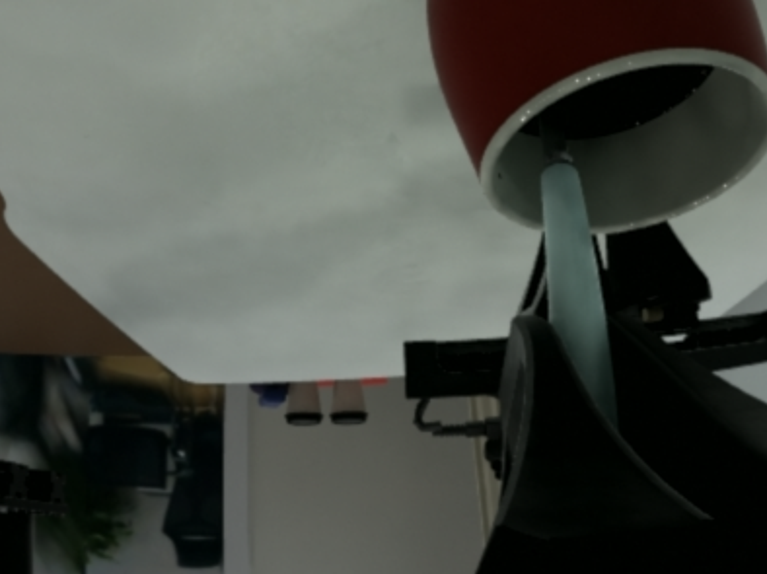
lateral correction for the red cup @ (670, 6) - 1.8 centimeters right
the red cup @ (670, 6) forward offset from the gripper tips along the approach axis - 1.1 centimeters
